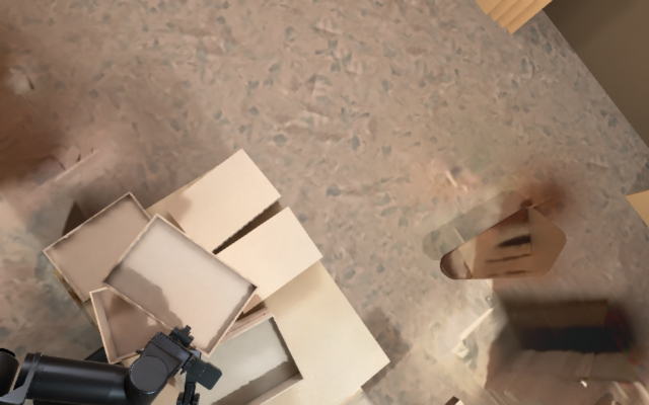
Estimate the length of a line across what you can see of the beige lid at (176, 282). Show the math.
Real size ≈ 35.8 cm
Endpoints: (127, 247), (233, 322)
Size in the image = √((233 - 127)² + (322 - 247)²) = 130 px
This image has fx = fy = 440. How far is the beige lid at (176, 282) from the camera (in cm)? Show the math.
Depth = focal length × real size / size in the image = 440 × 35.8 / 130 = 121.2 cm
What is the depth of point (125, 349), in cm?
143.4
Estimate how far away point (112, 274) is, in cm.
119.7
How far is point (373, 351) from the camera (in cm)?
176.4
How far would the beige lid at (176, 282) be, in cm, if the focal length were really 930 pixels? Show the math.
Depth = focal length × real size / size in the image = 930 × 35.8 / 130 = 256.1 cm
